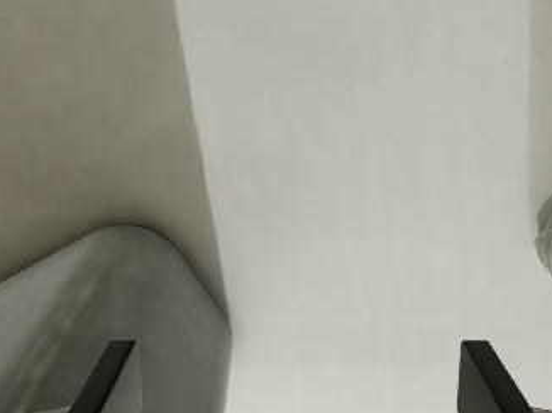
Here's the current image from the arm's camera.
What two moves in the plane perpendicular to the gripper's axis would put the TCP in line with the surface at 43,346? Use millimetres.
100 to the left; 36 down

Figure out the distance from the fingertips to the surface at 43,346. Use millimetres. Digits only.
124

